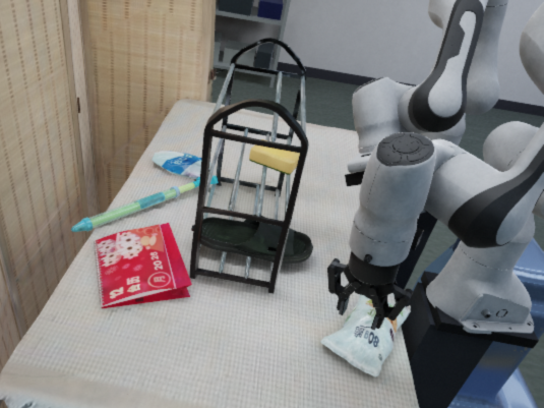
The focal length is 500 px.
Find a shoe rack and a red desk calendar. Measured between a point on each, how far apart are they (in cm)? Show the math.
Shoe rack: pixel (201, 198), depth ≈ 94.5 cm
Red desk calendar: pixel (145, 276), depth ≈ 100.2 cm
Difference across the image ≈ 19.0 cm
Depth difference = 100.2 − 94.5 = 5.7 cm
Straight-line distance = √(difference across the image² + depth difference²) = √(19.0² + 5.7²) = 19.8 cm
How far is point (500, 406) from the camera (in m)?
1.454
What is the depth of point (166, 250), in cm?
106.3
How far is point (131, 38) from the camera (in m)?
1.766
